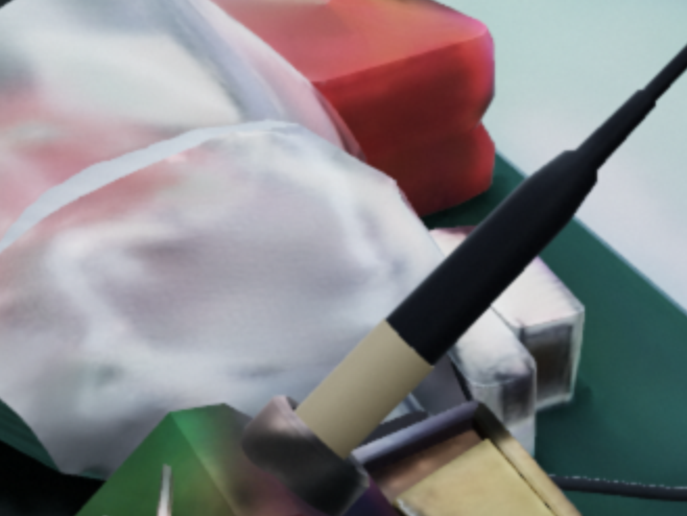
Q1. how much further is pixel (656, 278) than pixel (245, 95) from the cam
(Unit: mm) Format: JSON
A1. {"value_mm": 1353}

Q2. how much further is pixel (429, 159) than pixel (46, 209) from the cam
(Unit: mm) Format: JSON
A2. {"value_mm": 162}

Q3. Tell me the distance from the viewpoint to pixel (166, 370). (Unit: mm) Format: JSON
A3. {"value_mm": 481}

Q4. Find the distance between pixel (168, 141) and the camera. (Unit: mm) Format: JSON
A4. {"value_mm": 521}

